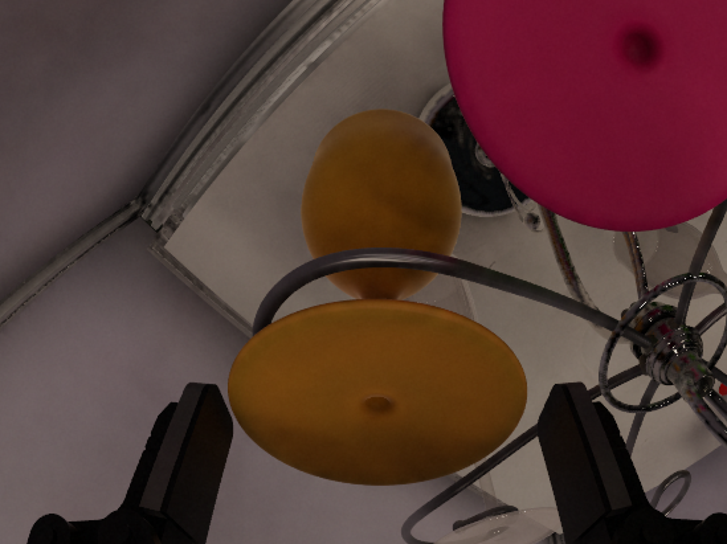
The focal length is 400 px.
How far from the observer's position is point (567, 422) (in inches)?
3.19

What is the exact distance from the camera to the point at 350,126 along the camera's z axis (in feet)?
0.64

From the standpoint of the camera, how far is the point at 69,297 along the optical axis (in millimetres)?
376

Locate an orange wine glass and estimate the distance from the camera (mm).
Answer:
(409, 373), 90 mm

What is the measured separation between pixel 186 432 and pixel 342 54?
0.37 metres

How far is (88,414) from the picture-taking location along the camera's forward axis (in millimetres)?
320

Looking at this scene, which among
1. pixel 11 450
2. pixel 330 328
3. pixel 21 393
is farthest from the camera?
pixel 21 393

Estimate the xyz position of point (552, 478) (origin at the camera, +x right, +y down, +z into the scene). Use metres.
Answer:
(0.047, 0.052, 0.085)

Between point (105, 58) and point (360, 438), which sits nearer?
point (360, 438)

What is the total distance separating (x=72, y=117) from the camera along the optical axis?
209 millimetres

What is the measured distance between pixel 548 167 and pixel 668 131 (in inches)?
1.08

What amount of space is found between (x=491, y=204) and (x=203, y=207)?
326mm

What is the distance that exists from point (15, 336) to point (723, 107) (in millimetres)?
497

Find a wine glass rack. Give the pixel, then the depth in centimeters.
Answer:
(669, 352), 9.7 centimeters

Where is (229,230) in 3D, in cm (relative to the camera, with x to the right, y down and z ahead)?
(-15.9, -4.9, 46.1)

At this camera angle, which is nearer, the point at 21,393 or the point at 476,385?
the point at 476,385

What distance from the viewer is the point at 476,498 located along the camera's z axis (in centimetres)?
74.7

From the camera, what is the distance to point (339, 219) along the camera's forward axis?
15.1 cm

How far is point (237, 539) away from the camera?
35.4 cm
